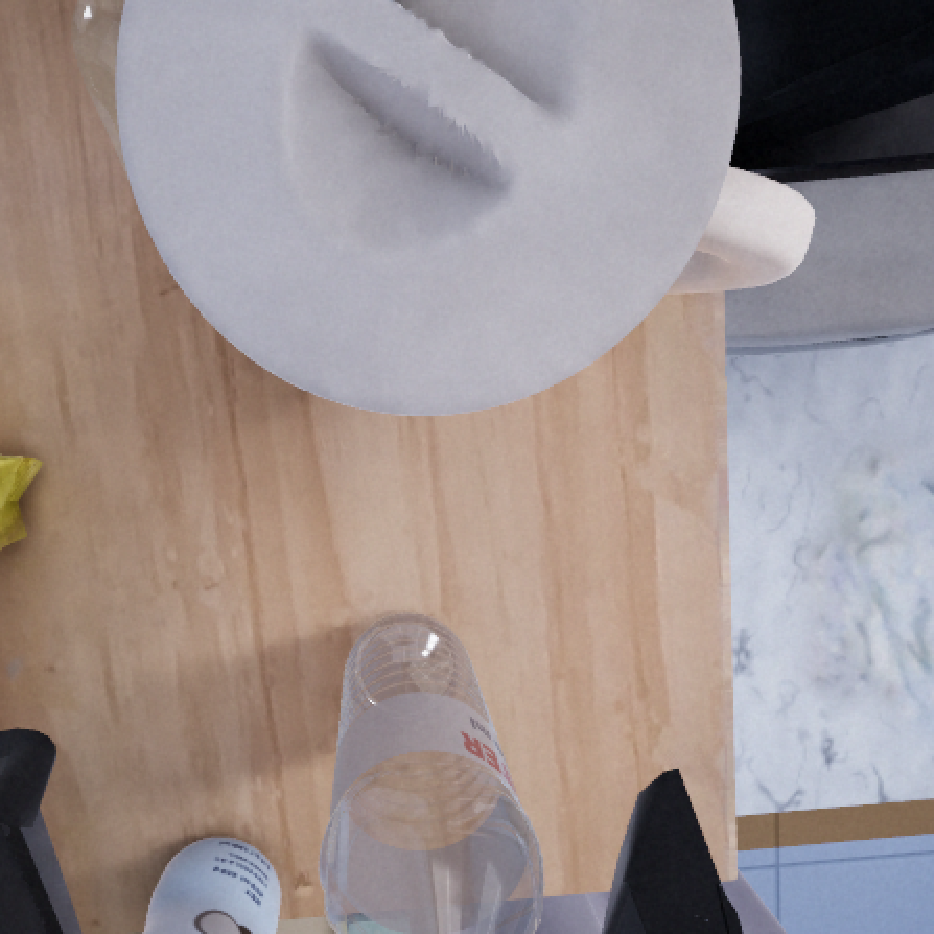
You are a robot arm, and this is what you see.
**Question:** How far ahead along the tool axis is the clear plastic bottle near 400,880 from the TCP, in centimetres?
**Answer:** 2.9

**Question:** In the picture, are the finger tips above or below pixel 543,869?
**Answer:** above

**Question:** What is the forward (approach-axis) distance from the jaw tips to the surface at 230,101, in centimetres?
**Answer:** 11.0

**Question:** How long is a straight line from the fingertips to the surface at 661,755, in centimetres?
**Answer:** 32.9

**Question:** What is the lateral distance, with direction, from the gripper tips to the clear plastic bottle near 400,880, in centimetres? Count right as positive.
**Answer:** +1.0

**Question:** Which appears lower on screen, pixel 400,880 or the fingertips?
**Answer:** pixel 400,880

